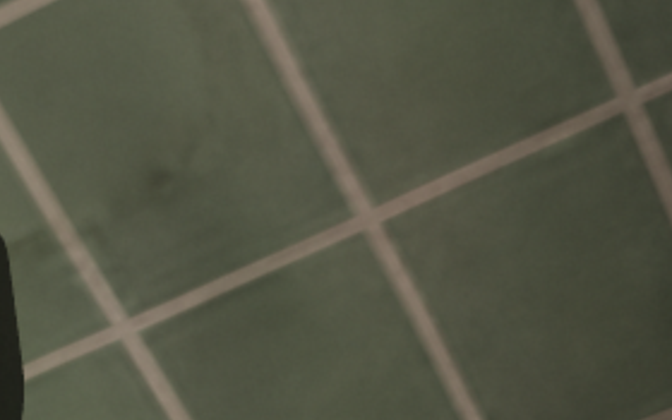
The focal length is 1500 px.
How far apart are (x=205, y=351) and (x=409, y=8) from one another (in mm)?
57

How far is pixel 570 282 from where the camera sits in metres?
0.210

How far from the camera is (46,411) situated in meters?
0.218

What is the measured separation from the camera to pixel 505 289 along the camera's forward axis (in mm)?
210

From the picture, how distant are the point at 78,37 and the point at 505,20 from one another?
0.183ft

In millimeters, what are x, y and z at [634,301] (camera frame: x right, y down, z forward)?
(42, 13, 210)

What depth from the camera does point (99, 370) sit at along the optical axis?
0.215m

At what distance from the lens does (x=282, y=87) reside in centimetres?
20.0

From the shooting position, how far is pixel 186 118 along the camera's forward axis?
0.662 ft

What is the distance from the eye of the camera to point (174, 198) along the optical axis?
0.206 metres

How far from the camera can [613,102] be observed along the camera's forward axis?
200mm

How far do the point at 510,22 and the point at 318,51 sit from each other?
0.083 feet

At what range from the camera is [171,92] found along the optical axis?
7.89 inches

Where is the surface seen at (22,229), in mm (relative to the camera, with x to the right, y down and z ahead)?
(-43, 3, 208)

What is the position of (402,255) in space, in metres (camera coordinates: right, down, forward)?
(0.009, 0.006, 0.208)
